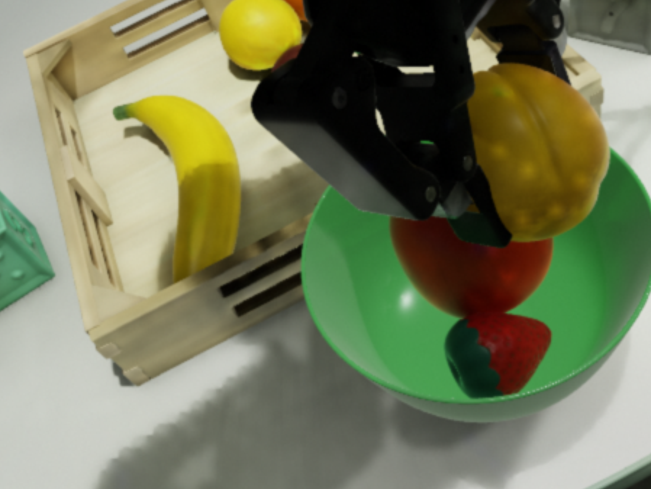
More than 290 millimeters between the camera and the yellow banana at (210,148)? -> Yes.
Where along the depth axis is the gray block at (622,28), counting from the camera? -> The camera is 460 millimeters from the gray block at (622,28).
In terms of distance to the camera, which is greater: the strawberry at (502,362) or the yellow fruit at (548,190)? -> The strawberry is further away.
Along the viewing direction, how far away is the point at (22,22)? -> The point at (22,22) sits about 697 millimeters away.
